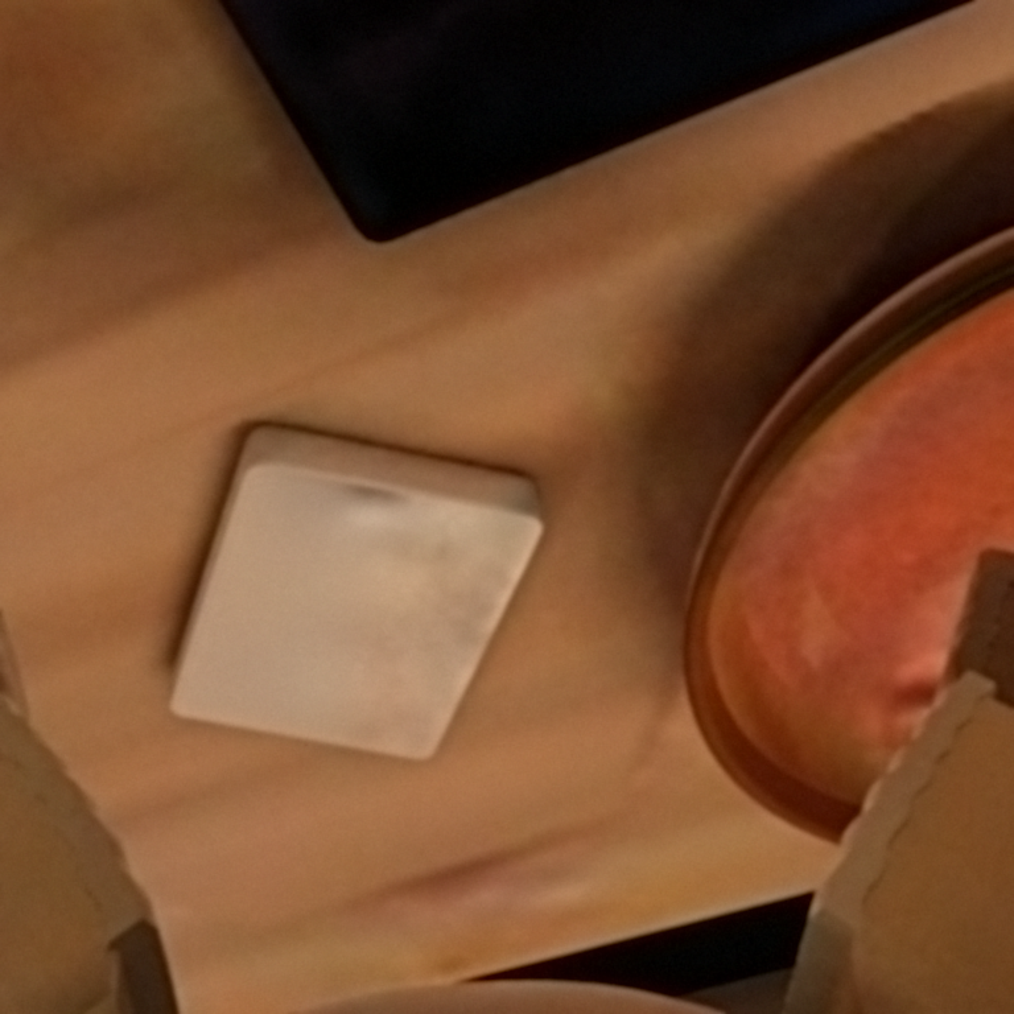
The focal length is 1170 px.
Q1. I'm wondering whether the white rectangular block located at x=367, y=588 is less wide than 50 mm. Return a boolean.
A1. False

Q2. The white rectangular block located at x=367, y=588 is how far from the camera, in mm?
A2. 293 mm

